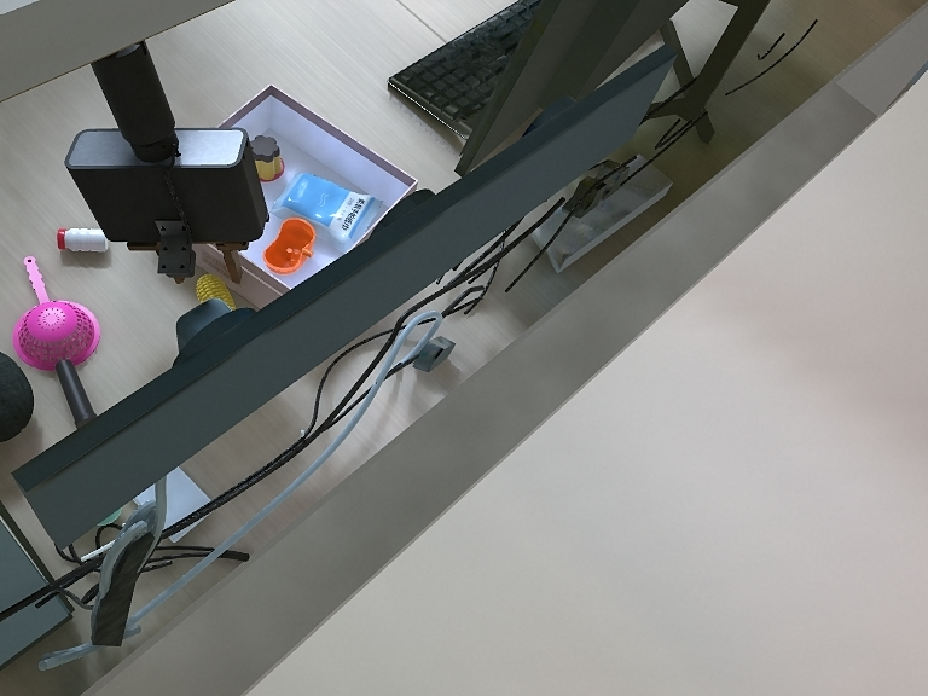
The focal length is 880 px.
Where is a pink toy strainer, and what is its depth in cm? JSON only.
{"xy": [38, 312], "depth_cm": 81.3}
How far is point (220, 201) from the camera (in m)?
0.73
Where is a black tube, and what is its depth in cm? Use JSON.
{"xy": [71, 386], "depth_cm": 79.8}
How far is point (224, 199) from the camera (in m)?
0.73
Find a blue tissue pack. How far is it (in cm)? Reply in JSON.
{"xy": [319, 202], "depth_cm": 94.2}
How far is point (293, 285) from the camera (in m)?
0.92
